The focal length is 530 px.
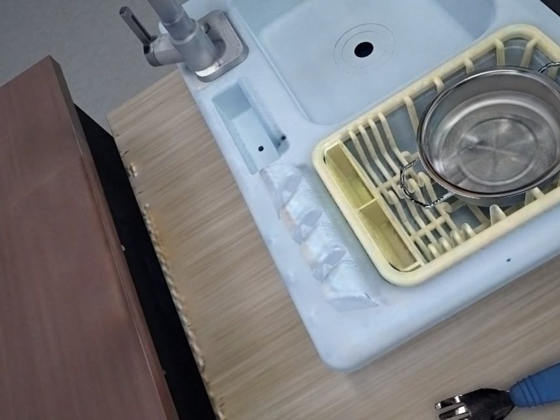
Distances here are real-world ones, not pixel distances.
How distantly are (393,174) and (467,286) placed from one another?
0.445ft

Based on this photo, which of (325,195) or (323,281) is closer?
(323,281)

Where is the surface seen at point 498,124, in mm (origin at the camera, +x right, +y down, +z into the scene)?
(159, -62, 383)

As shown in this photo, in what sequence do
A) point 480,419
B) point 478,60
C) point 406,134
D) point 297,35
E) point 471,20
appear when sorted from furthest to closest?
1. point 297,35
2. point 471,20
3. point 406,134
4. point 478,60
5. point 480,419

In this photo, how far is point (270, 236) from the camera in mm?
386

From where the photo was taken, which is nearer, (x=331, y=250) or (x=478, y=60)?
(x=331, y=250)

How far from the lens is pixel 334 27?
0.531 m

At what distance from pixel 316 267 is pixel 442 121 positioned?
0.501 ft

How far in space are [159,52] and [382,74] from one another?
19.9 centimetres

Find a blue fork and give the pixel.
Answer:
(484, 404)

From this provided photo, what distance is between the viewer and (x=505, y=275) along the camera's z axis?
31.9 centimetres

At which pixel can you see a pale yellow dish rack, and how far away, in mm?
[343, 184], 385 mm

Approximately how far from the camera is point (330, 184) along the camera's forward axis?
1.239 feet

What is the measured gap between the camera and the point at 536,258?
1.041 feet

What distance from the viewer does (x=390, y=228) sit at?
0.392 metres

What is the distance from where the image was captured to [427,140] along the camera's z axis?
37.9 cm

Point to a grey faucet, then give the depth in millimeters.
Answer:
(169, 44), 457 millimeters

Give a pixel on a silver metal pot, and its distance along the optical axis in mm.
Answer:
(462, 143), 389 mm

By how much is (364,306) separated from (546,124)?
0.182m

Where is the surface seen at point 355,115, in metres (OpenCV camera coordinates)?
(0.058, -0.072, 0.405)

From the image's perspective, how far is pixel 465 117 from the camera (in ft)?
1.301
